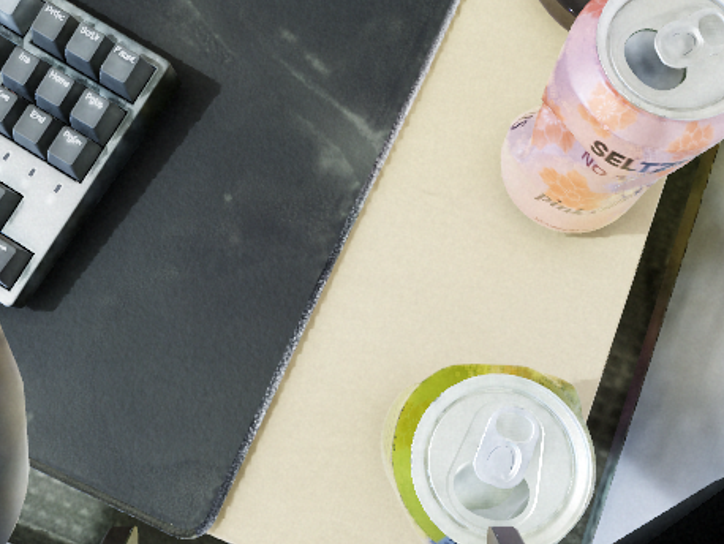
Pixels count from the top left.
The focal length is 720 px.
spatial distance the yellow can seen at (533,442) to the surface at (166,166) (m) = 0.22
estimated depth of the pink can seen at (647,106) (m) = 0.24
the surface at (427,127)/the yellow can seen at (533,442) farther from lens = surface at (427,127)
